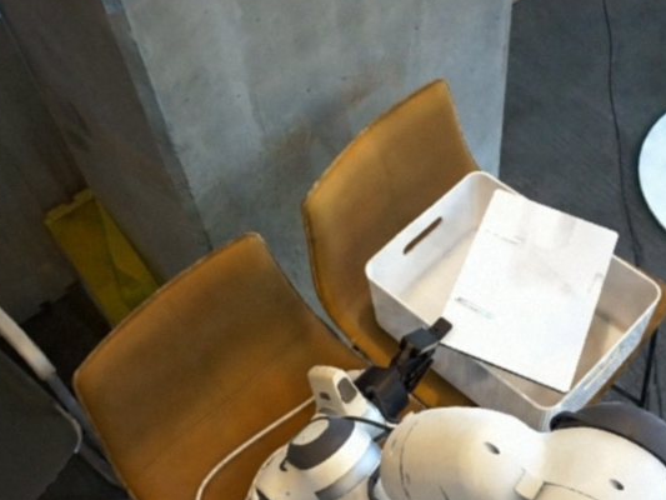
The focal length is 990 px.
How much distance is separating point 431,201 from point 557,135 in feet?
3.78

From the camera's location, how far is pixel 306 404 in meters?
1.65

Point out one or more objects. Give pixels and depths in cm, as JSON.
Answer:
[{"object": "white lid", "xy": [537, 333], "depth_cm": 138.2}]

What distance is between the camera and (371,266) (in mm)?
1591

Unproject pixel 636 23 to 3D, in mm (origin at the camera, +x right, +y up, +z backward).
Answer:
(917, 685, -2987)

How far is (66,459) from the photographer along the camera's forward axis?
1.93m

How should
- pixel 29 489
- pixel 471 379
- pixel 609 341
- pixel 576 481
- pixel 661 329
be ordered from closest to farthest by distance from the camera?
pixel 576 481 → pixel 471 379 → pixel 609 341 → pixel 29 489 → pixel 661 329

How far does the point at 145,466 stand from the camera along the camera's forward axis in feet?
5.11

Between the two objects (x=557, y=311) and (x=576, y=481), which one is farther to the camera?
(x=557, y=311)

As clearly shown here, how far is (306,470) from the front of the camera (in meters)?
1.14

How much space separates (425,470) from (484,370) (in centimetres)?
60.0

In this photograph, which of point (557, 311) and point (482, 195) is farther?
point (482, 195)

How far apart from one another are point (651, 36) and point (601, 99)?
11.46 inches

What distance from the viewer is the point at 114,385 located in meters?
1.44

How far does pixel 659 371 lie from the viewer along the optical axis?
2.38 m

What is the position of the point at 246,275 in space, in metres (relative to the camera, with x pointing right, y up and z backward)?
(-0.133, -0.040, -1.525)

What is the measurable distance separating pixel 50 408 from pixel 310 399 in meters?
0.61

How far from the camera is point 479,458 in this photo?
84.3 cm
